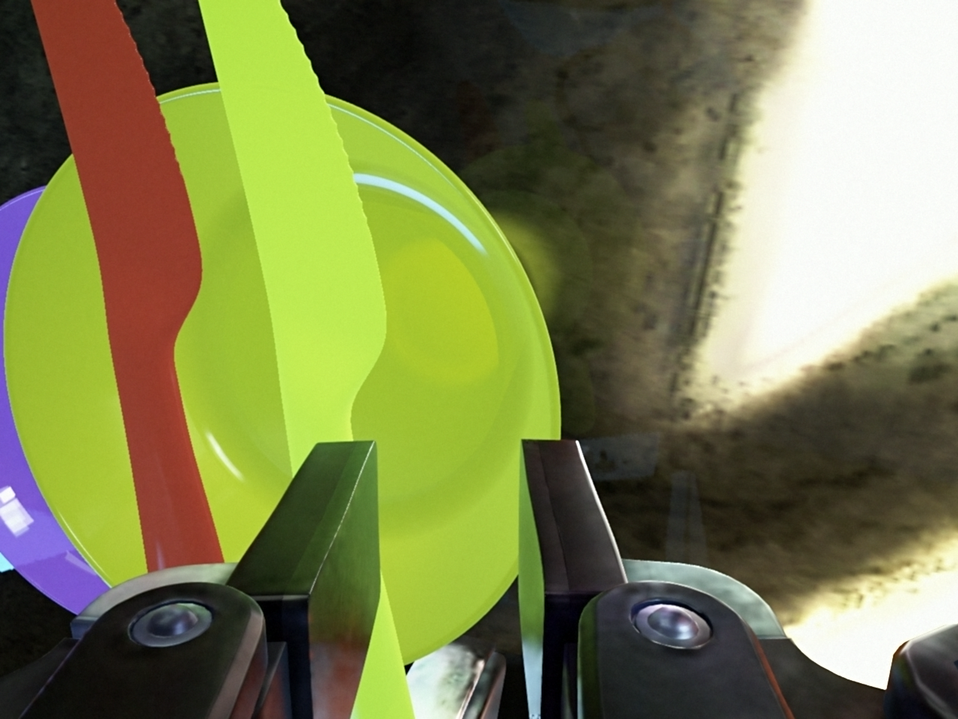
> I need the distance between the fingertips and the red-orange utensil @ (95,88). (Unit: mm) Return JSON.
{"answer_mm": 105}
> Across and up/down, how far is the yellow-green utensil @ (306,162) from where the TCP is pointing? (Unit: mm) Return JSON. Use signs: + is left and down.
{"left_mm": 26, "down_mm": -44}
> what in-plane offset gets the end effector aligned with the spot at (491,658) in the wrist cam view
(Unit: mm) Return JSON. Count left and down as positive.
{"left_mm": -8, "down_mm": 103}
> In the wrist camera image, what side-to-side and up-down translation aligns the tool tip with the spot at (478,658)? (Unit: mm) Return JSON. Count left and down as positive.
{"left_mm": -4, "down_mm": 97}
